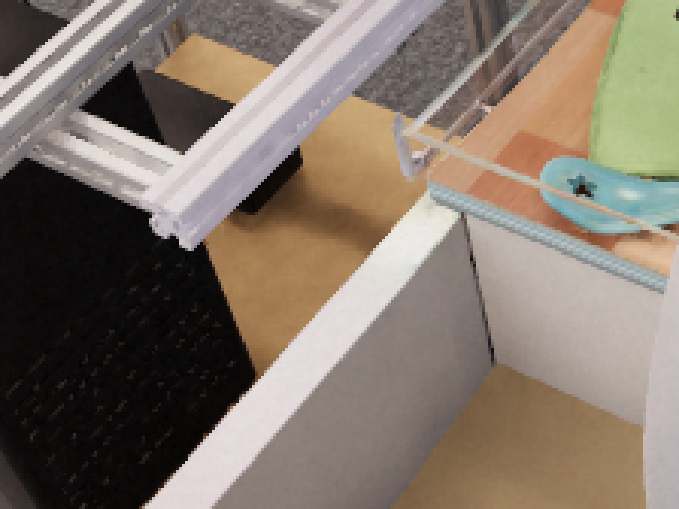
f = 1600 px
**What's the camera depth reading for pixel (228,74) (centimetres)? Answer in JSON.**
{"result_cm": 118.0}

**If you measured from the camera, how much farther would pixel (62,13) be than pixel (71,483) (centimetres)? Answer in JSON.**
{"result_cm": 68.2}

**How far is pixel (401,92) away from pixel (71,483) (centimetres)? Answer in JSON.**
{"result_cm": 61.2}

**Depth reading at pixel (586,368) (centimetres)? Answer in JSON.**
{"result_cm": 58.8}

**How far does pixel (228,74) sit from pixel (586,368) (centimetres)? Answer in JSON.**
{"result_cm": 64.0}

**Say the depth of pixel (401,92). Measure in centimetres. Answer in JSON.**
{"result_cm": 138.8}

**Does the gap between the lens and pixel (319,131) exceed 60cm? Answer in JSON.**
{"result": true}

**So how far away from us is pixel (71,316) in this picture (centimetres)? Answer in JSON.**
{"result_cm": 82.7}

